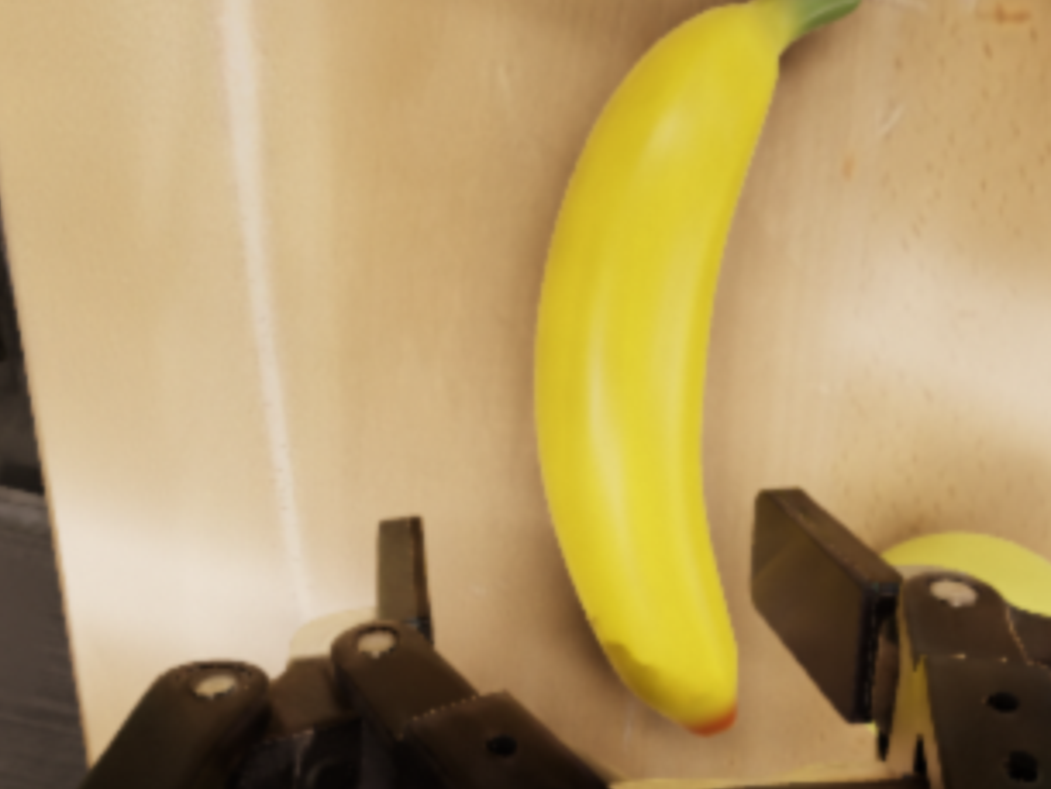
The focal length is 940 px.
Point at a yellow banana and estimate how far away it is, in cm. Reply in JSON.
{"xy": [642, 198], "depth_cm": 18.3}
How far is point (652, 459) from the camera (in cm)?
20.1
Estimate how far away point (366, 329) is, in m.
0.22
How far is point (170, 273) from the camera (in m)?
0.22
